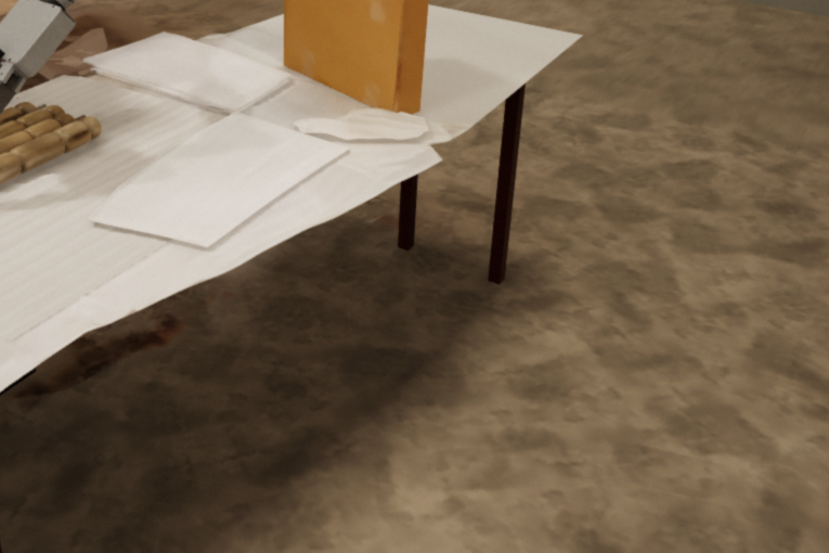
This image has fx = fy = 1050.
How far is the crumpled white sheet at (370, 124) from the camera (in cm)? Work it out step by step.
True size ≈ 26.3 cm
Edges: (292, 124), (425, 124)
Apparent size = 425 − 292 = 133 px
Distance from the camera = focal length × true size / apparent size = 1050 × 26.3 / 133 = 207.6 cm
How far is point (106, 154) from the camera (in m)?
1.969
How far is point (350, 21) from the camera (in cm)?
216.5
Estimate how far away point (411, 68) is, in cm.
210.9
